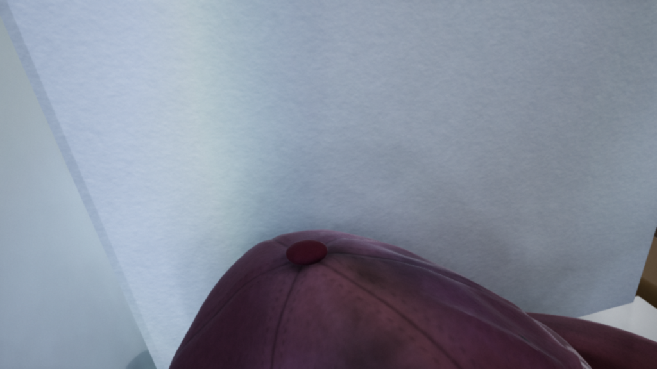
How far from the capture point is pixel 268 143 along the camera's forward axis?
0.654 ft

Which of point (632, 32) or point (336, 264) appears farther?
point (632, 32)

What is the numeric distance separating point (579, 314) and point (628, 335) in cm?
8.2

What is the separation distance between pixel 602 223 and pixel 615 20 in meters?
0.138

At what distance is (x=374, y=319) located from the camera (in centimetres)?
10.6

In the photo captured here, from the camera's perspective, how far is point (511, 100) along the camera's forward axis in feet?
0.719

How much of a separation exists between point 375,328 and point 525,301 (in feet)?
0.777

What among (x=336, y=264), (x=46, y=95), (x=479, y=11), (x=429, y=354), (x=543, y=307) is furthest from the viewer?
(x=543, y=307)

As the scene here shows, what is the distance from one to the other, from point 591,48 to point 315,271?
0.662ft

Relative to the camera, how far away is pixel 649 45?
224 millimetres

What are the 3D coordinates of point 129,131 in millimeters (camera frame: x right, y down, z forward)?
(-92, -25, 182)

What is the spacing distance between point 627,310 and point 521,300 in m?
0.101

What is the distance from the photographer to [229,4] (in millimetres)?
169

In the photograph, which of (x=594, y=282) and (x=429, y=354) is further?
(x=594, y=282)

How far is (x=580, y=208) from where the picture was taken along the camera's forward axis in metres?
0.266

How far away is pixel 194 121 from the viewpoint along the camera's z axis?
0.187 meters

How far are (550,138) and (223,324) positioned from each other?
210 mm

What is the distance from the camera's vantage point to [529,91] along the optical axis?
0.219m

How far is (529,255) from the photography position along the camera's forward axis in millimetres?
274

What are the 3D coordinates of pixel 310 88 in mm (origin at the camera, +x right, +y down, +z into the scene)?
(-9, -47, 192)

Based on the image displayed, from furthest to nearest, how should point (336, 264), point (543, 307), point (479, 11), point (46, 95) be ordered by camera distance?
point (543, 307) > point (479, 11) > point (46, 95) > point (336, 264)

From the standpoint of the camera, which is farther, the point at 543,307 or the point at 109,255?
the point at 543,307

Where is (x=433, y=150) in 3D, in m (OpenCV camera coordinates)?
(0.059, -0.019, 0.222)
